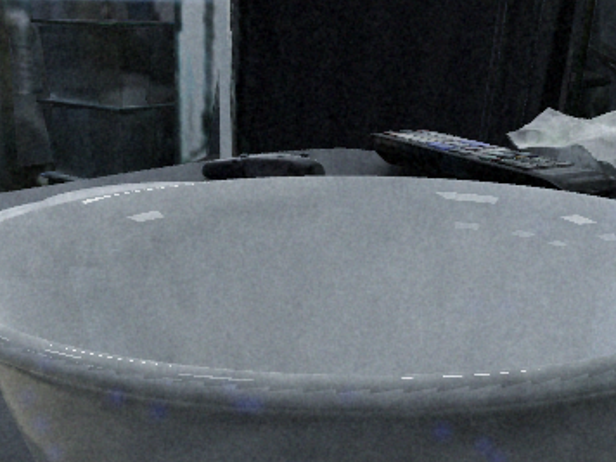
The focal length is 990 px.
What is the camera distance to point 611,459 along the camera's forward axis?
0.132m

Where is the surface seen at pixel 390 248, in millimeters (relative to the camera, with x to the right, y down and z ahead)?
(20, 4, 243)

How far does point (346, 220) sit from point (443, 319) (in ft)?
0.113

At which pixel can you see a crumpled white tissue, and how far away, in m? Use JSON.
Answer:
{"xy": [603, 141], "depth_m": 0.576}

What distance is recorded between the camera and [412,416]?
114 mm

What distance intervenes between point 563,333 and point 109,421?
4.74 inches

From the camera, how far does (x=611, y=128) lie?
0.583 m

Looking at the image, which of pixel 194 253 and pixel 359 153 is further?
pixel 359 153

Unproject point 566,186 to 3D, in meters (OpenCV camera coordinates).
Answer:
(0.139, -0.024, 0.521)

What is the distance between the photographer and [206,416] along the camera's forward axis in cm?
12.0

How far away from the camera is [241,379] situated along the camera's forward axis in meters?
0.113

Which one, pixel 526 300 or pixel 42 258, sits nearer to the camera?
pixel 42 258

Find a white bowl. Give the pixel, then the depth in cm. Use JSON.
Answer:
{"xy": [507, 424], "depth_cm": 11.9}

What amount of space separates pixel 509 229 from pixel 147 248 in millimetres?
84

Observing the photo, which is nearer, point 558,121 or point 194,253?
point 194,253

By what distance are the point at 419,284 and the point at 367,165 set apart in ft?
1.570

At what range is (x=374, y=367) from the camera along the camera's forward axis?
0.239m

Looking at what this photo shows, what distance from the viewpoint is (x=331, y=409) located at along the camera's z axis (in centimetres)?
11.2

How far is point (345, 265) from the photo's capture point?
0.244 m
